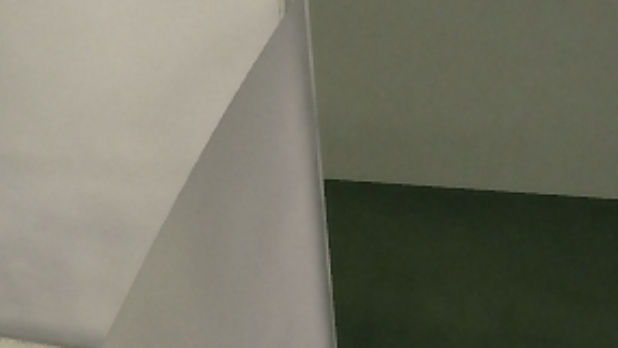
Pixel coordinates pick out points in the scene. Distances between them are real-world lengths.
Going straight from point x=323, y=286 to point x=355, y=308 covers 1.46 m.
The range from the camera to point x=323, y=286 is 1.63 m.
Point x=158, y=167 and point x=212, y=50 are 0.29 m apart.
